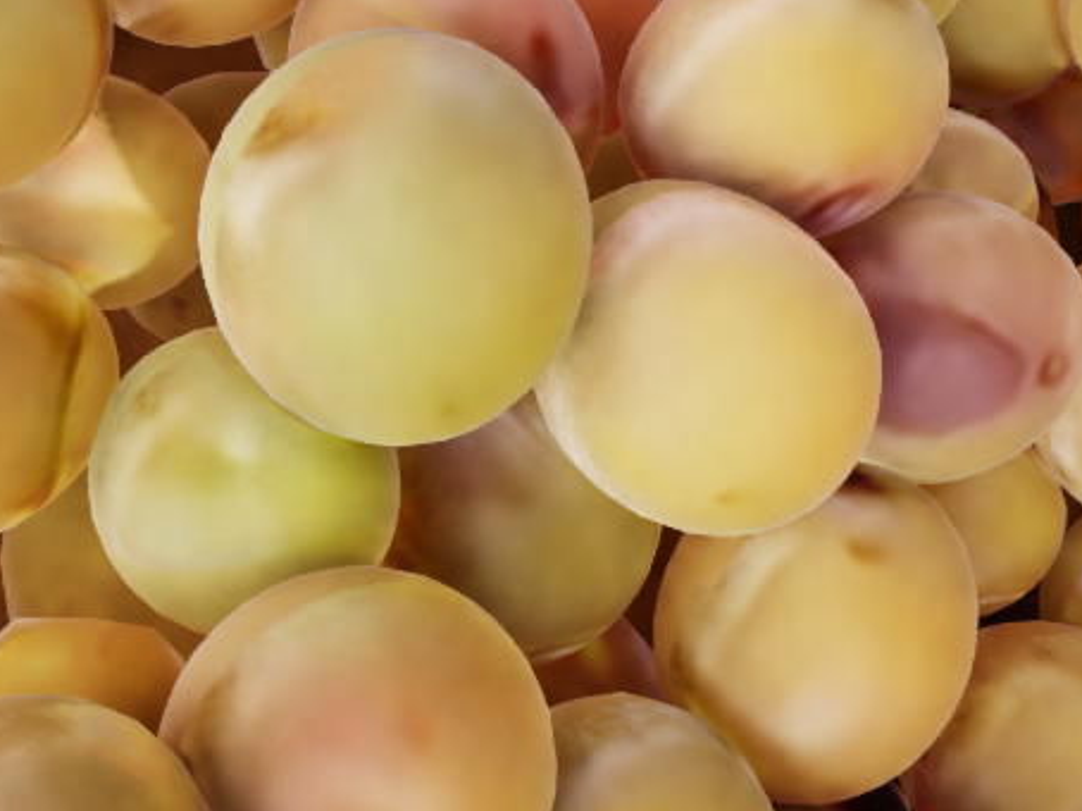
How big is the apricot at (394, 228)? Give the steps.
Physical size ≈ 4.6 cm
Endpoints: (394, 29), (394, 445)
Size in pixels = 445 - 29 = 416 px
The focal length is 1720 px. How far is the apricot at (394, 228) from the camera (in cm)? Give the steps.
Depth = focal length · physical size / size in pixels = 1720 · 4.6 / 416 = 19.0 cm
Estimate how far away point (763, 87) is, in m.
0.214
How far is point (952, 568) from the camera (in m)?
0.225
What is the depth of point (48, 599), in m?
0.234
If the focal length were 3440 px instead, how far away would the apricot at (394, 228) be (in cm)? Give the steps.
Depth = focal length · physical size / size in pixels = 3440 · 4.6 / 416 = 38.0 cm
